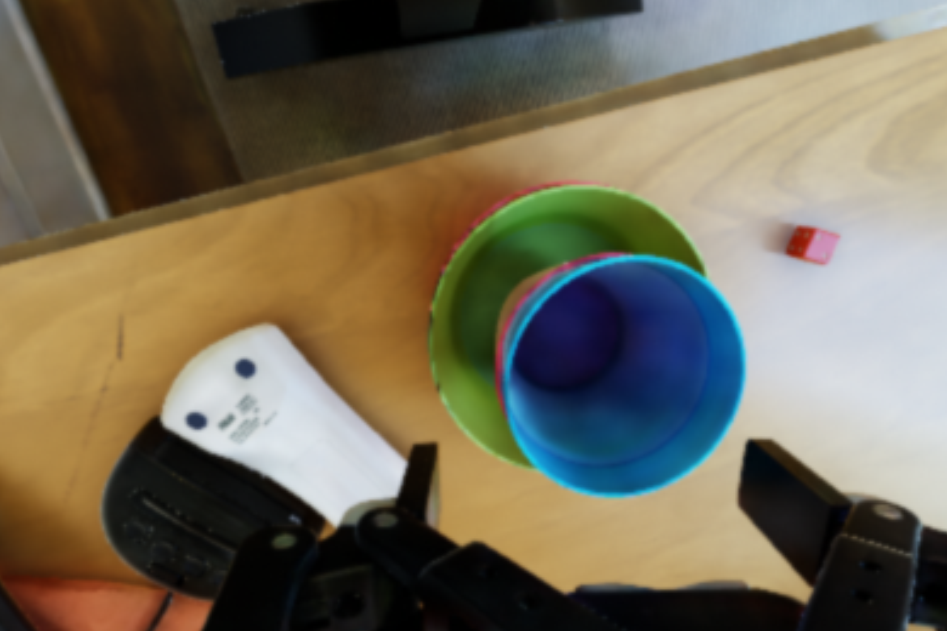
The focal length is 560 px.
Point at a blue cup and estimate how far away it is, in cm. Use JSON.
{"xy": [583, 345], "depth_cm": 25.1}
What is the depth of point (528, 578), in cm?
8.7
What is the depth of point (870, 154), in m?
0.27
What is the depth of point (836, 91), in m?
0.26
